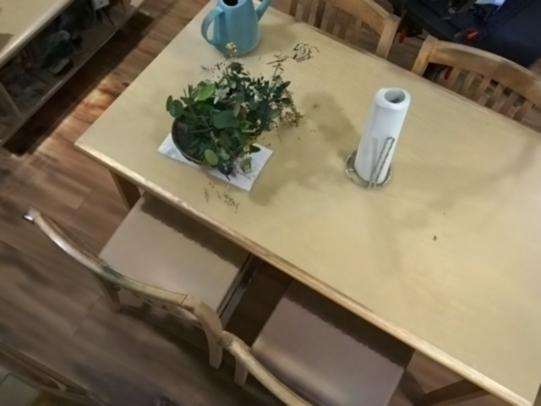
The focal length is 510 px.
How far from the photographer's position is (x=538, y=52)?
1552mm

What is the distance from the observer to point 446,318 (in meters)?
1.212

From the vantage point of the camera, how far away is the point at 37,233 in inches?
80.58

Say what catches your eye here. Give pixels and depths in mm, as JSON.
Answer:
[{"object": "dining chair", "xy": [387, 24], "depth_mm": 1519}, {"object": "plant", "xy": [222, 135], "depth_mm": 1215}, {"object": "wooden chair", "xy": [160, 272], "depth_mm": 1530}]

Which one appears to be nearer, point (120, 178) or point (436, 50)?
point (436, 50)

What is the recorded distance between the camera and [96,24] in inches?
96.05

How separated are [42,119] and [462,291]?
6.311 feet

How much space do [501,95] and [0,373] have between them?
7.803 feet

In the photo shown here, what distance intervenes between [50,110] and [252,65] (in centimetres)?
123.0

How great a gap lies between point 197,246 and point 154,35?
1430mm

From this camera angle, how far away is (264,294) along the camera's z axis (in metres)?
1.974

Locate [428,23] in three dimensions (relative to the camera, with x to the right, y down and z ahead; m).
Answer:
(0.494, -0.560, 1.587)

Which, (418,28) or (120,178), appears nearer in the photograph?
(120,178)

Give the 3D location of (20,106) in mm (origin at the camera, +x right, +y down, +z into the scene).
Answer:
(-1084, -420, 2207)

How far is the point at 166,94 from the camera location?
1476mm

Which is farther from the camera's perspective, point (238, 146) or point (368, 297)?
point (238, 146)

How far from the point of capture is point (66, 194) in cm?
213.3

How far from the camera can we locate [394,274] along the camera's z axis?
125.7 cm
